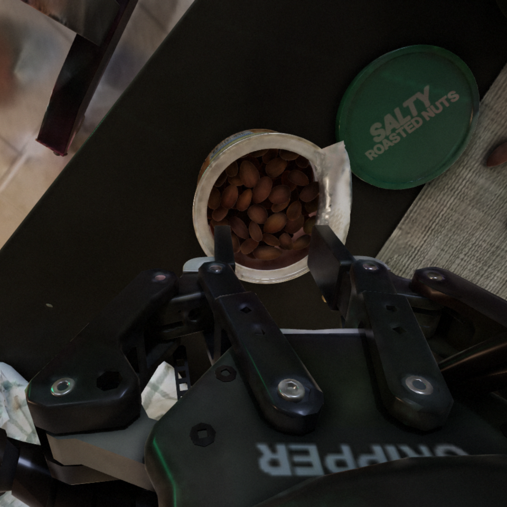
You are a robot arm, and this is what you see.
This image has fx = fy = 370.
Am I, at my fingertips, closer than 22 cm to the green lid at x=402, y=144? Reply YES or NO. YES
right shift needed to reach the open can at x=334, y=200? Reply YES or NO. YES
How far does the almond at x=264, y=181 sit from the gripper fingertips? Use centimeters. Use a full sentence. The distance separating the almond at x=264, y=181 from the fingertips is 6.1 cm.
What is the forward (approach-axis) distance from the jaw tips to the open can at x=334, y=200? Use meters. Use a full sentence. In the gripper's forward direction, the gap from the tips to the open can at x=334, y=200 measures 0.035 m.
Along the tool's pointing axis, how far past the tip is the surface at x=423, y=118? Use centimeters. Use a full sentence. The forward distance from the fingertips along the tool axis to the surface at x=423, y=118 is 9.4 cm.
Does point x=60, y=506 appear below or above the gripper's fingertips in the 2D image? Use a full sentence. Point x=60, y=506 appears below the gripper's fingertips in the 2D image.
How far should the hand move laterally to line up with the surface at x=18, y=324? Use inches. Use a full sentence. The lateral move that lines the hand up with the surface at x=18, y=324 is 7.2 in left.
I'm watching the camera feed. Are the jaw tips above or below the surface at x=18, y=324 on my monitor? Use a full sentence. In the frame, the jaw tips are above the surface at x=18, y=324.
